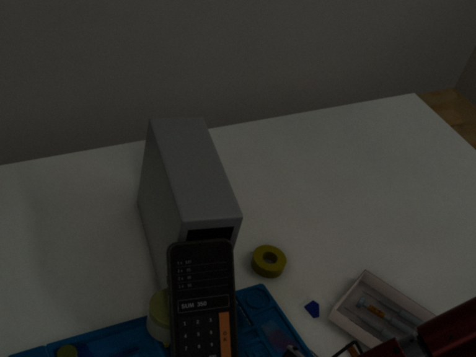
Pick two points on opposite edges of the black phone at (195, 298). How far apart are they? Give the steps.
Actual span ≈ 8.1 cm
Endpoints: (167, 300), (235, 297)
Apparent span = √((235 - 167)² + (300 - 297)²) = 68 px
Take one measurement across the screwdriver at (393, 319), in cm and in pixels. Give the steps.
Actual span ≈ 8.4 cm
Endpoints: (358, 300), (415, 332)
Apparent span = √((415 - 358)² + (332 - 300)²) = 65 px
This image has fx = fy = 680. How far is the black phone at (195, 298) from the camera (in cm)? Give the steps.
Depth = focal length × actual span / apparent span = 680 × 8.1 / 68 = 81.0 cm
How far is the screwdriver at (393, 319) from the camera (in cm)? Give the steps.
Depth = focal length × actual span / apparent span = 680 × 8.4 / 65 = 87.9 cm
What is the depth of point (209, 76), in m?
2.199
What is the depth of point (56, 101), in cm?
196.7
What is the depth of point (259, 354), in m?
0.834
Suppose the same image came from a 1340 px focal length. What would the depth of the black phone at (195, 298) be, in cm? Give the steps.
Depth = focal length × actual span / apparent span = 1340 × 8.1 / 68 = 159.6 cm
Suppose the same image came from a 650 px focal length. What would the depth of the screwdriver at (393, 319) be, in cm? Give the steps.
Depth = focal length × actual span / apparent span = 650 × 8.4 / 65 = 84.0 cm
